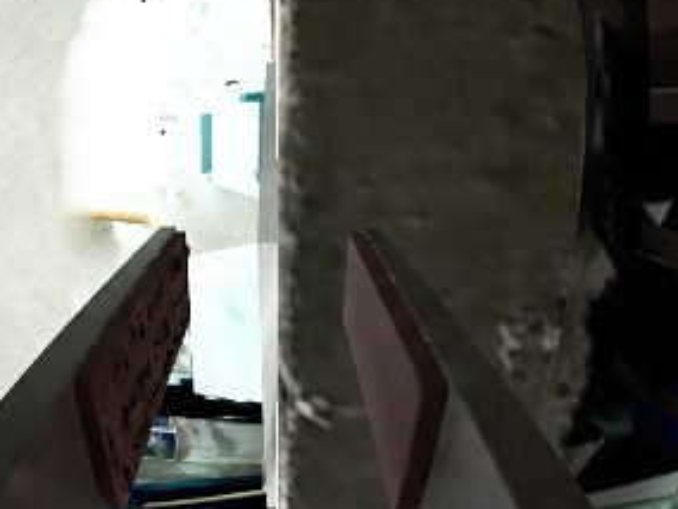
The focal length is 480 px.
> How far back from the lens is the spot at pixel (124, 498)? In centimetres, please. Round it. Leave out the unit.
5
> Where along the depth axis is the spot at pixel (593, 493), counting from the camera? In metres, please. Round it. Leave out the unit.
0.33
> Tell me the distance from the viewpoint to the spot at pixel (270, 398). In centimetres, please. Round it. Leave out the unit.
12
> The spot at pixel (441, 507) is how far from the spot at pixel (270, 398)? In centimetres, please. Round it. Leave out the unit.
9
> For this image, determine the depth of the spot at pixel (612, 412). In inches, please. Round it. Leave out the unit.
12
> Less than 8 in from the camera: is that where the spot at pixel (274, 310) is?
yes
